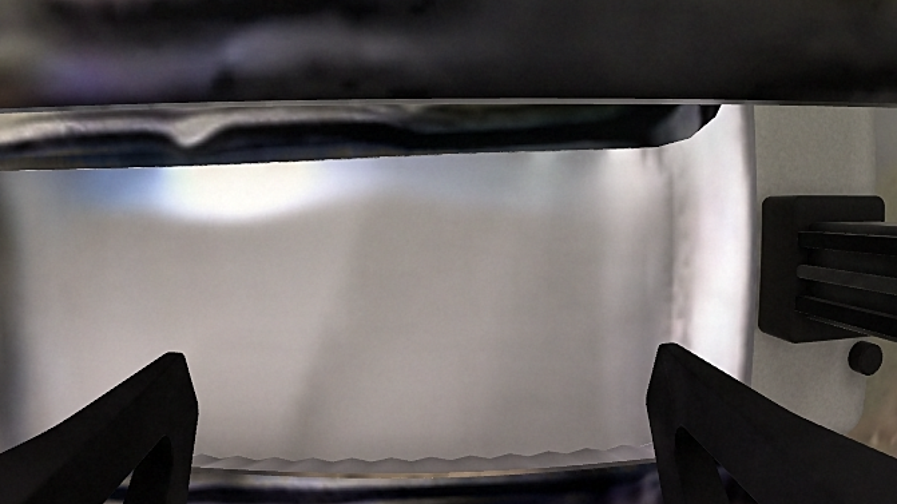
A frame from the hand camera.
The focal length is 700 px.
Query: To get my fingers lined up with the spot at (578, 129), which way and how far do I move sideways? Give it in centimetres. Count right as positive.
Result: 2.8
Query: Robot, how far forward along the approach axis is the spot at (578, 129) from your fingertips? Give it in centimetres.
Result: 2.5
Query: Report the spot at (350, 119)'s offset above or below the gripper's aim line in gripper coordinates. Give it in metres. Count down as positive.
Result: -0.038
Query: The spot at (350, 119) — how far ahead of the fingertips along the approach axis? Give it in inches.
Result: 0.9
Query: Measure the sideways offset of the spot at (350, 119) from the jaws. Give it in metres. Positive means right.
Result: -0.012
